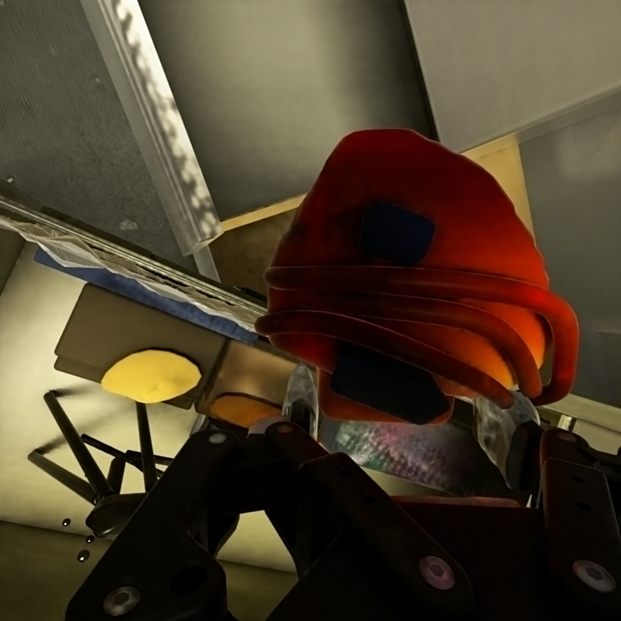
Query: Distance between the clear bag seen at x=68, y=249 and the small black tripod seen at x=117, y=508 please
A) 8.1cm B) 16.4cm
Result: B
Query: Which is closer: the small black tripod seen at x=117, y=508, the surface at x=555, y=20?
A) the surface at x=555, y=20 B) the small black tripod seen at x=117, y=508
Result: A
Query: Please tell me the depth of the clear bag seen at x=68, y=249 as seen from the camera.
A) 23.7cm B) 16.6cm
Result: A
